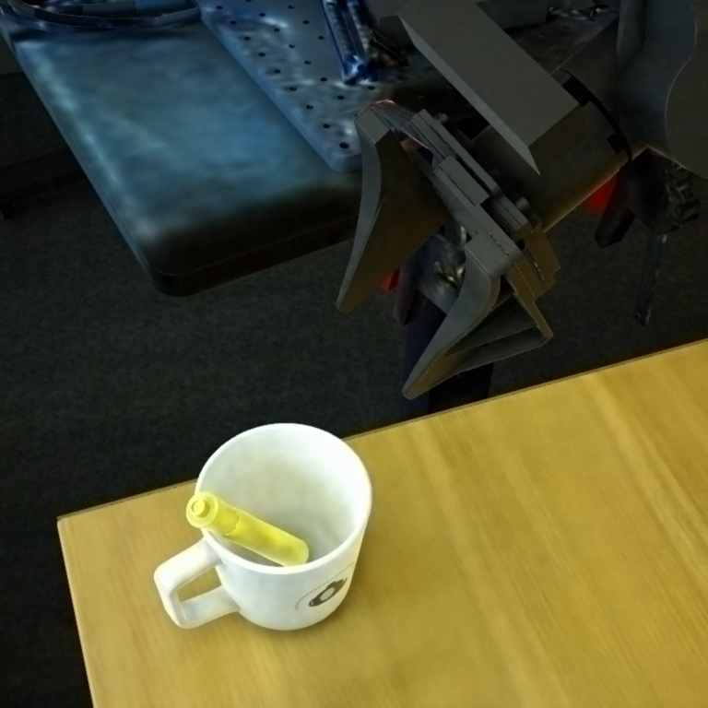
### Would the yellow marker at (254,528) be more than 94 cm from the camera in this shot? (yes/no)
No.

### distance from camera to the spot at pixel (631,298)? Report lengths in cm.
182.3 cm from the camera.

### What's the straight distance from the yellow marker at (254,528) over to the spot at pixel (367,390)? Report lengths in cm.
About 111.5 cm, straight-line.

### how far between the spot at pixel (572,390) and the spot at pixel (349,196)
Report lengths in cm.
The distance is about 20.7 cm.

### Does the camera see the spot at pixel (666,59) from a shorter distance than the spot at pixel (572,390)? (yes/no)
Yes.

### Given the spot at pixel (367,390) and the spot at pixel (349,196), return the one closer to the camera.
The closer one is the spot at pixel (349,196).

### What's the distance from my viewpoint to the spot at pixel (100,606)? Report lengths in cm.
About 60.6 cm from the camera.

### How much distance separates the camera from the spot at pixel (357,54)? Report lengths in cm.
Its depth is about 74.7 cm.

